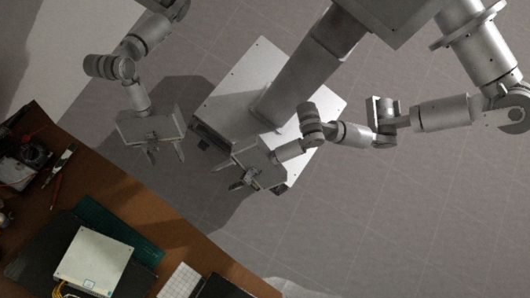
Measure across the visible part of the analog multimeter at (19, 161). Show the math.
Actual size ≈ 10.7 cm
Edge pixels: (8, 151), (36, 177)
Size in pixels = √((36 - 8)² + (177 - 151)²) = 38 px
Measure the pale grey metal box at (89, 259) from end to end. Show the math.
Actual size ≈ 15.6 cm
Edge pixels: (67, 250), (122, 273)
Size in pixels = √((122 - 67)² + (273 - 250)²) = 60 px
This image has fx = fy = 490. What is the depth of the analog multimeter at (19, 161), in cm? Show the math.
Depth = focal length · actual size / size in pixels = 490 · 10.7 / 38 = 138.0 cm
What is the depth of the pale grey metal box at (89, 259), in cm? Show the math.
Depth = focal length · actual size / size in pixels = 490 · 15.6 / 60 = 127.4 cm
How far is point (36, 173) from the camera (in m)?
1.419
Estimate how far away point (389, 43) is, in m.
1.390
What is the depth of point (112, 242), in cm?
136.1
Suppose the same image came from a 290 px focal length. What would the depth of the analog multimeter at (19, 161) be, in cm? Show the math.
Depth = focal length · actual size / size in pixels = 290 · 10.7 / 38 = 81.7 cm
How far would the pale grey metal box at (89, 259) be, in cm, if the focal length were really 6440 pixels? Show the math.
Depth = focal length · actual size / size in pixels = 6440 · 15.6 / 60 = 1674.4 cm
